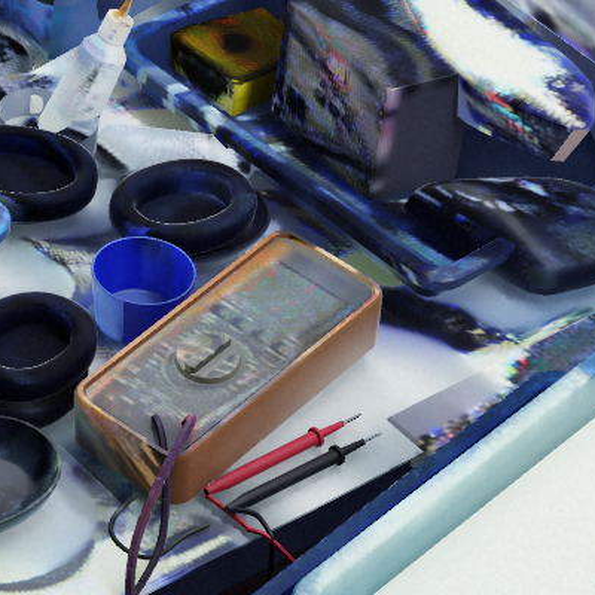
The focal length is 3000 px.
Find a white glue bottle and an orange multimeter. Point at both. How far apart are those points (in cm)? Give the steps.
White glue bottle: at (98, 78), depth ~ 199.1 cm
Orange multimeter: at (216, 338), depth ~ 180.3 cm
Offset in the image plane ~ 18.6 cm
Depth offset = 199.1 - 180.3 = 18.8 cm
Straight-line distance = sqrt(offset in the image plane**2 + depth offset**2) = sqrt(18.6**2 + 18.8**2) = 26.4 cm
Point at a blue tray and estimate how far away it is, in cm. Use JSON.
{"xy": [399, 247], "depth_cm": 192.0}
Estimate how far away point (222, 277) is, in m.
1.852
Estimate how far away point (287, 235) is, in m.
1.882
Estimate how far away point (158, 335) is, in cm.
181.6
